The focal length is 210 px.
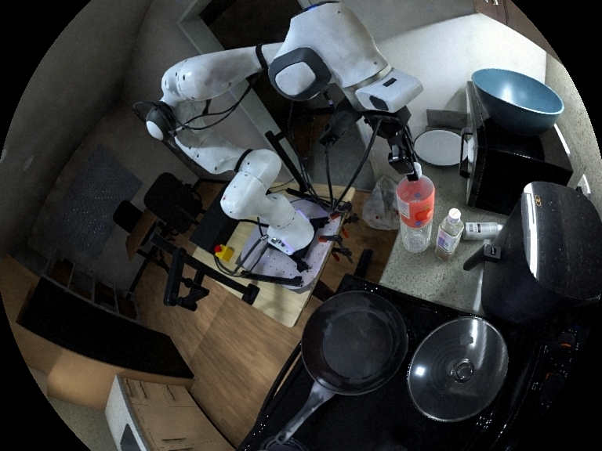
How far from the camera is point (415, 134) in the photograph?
0.97m

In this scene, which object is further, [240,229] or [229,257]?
[240,229]

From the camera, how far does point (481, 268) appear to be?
1.539ft

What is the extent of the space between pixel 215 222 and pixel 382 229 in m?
1.26

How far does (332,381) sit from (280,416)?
224 mm

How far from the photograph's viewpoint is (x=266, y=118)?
64.98 inches

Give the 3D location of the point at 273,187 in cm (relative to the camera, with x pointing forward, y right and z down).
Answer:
(124.2, -16.6, -22.6)

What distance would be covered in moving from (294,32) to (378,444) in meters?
0.84

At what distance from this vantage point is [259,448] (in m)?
0.39

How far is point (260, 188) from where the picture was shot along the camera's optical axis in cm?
61.5

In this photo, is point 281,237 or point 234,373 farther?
point 234,373

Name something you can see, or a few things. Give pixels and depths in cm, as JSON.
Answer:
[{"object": "fryer basket", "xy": [502, 309], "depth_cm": 30.5}, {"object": "glass pan lid", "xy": [454, 380], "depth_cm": 29.4}, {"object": "blue bowl", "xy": [512, 110], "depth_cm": 25.6}, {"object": "large clear bottle", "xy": [412, 198], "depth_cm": 40.1}, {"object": "black pan", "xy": [357, 338], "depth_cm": 49.3}, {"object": "small bottle", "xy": [451, 231], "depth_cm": 42.5}]

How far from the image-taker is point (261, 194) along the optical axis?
2.047 ft

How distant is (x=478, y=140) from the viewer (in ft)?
1.28

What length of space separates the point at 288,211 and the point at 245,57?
504 millimetres

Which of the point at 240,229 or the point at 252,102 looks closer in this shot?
the point at 240,229

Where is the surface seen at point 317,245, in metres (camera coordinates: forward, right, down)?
(0.878, 0.067, 0.083)

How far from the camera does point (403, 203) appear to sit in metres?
0.43
